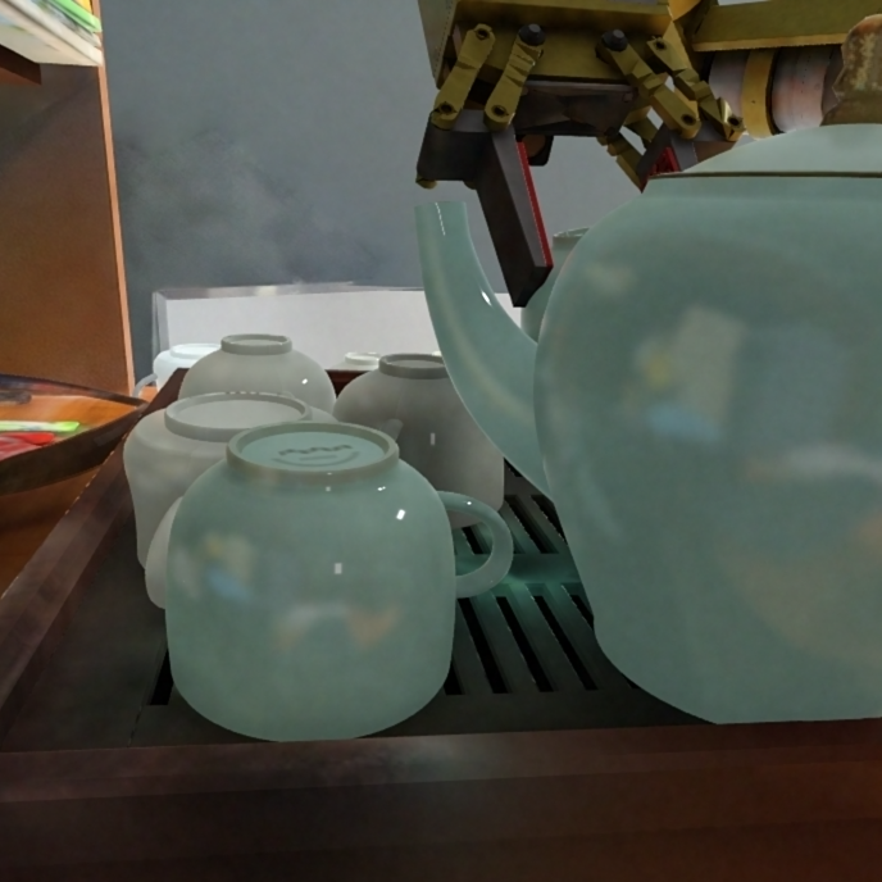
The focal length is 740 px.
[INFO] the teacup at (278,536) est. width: 63 millimetres.
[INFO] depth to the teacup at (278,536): 132 millimetres.
